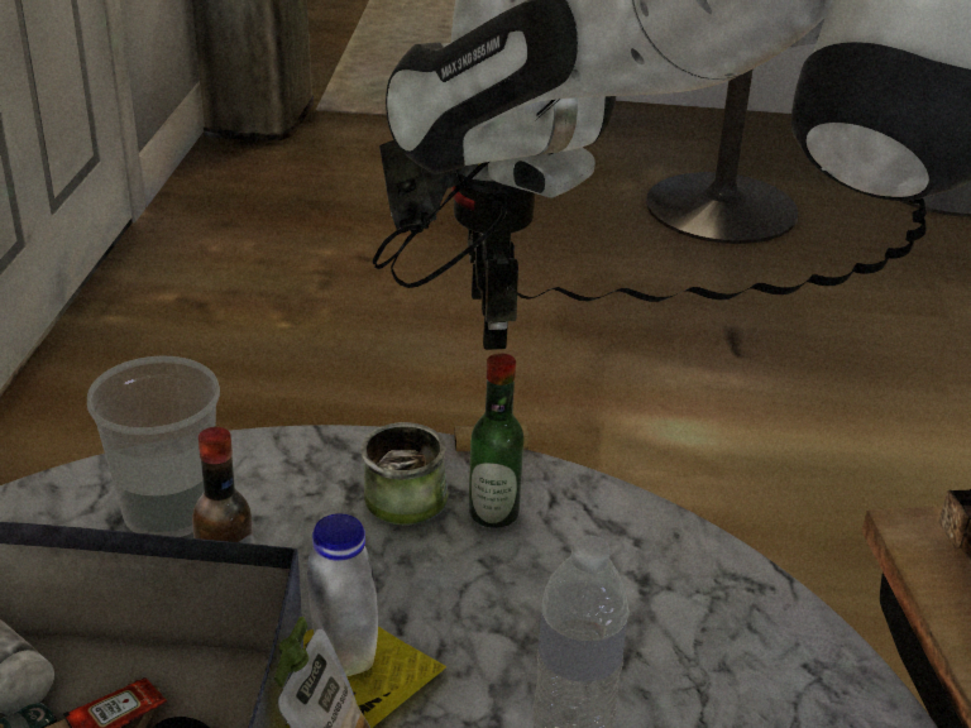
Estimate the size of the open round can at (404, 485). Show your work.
True span ≈ 10.1 cm
Endpoints: (401, 422), (407, 524)
Span in pixels = √((407 − 401)² + (524 − 422)²) = 102 px
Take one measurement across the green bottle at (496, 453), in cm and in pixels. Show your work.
True span ≈ 4.8 cm
Endpoints: (470, 453), (523, 455)
Span in pixels = √((523 − 470)² + (455 − 453)²) = 53 px
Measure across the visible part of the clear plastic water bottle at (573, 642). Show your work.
True span ≈ 6.2 cm
Endpoints: (538, 640), (623, 647)
Span in pixels = √((623 − 538)² + (647 − 640)²) = 85 px
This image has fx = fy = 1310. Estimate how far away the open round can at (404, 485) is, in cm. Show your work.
Depth = focal length × true span / span in pixels = 1310 × 10.1 / 102 = 129.7 cm
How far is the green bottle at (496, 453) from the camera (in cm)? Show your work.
Depth = focal length × true span / span in pixels = 1310 × 4.8 / 53 = 118.6 cm
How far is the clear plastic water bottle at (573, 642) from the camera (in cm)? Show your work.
Depth = focal length × true span / span in pixels = 1310 × 6.2 / 85 = 95.6 cm
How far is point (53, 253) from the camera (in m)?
2.860
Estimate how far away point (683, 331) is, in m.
2.960
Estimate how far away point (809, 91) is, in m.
0.689
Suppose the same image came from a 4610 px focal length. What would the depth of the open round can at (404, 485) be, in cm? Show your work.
Depth = focal length × true span / span in pixels = 4610 × 10.1 / 102 = 456.5 cm
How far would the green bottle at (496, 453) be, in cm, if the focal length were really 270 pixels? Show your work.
Depth = focal length × true span / span in pixels = 270 × 4.8 / 53 = 24.5 cm
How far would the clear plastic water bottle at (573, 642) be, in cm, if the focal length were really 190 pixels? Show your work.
Depth = focal length × true span / span in pixels = 190 × 6.2 / 85 = 13.9 cm
